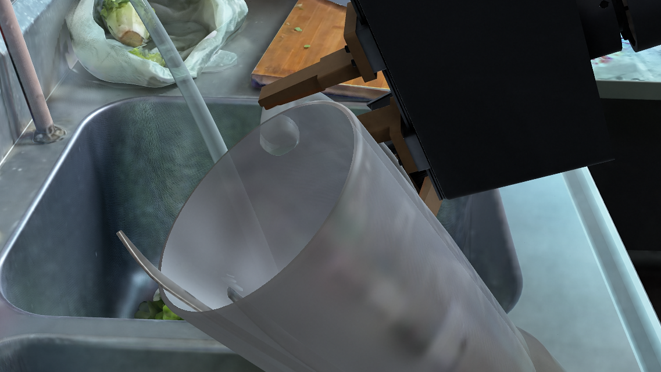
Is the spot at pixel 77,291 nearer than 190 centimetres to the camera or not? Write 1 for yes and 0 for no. 1
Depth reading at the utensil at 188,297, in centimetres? 33.8 centimetres
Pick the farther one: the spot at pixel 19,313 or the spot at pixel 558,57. the spot at pixel 19,313
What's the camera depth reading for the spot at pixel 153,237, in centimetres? 110.0 centimetres
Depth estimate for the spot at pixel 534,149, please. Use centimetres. 36.4 centimetres
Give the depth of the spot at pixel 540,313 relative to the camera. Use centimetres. 66.2 centimetres
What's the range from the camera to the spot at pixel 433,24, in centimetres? 32.5 centimetres
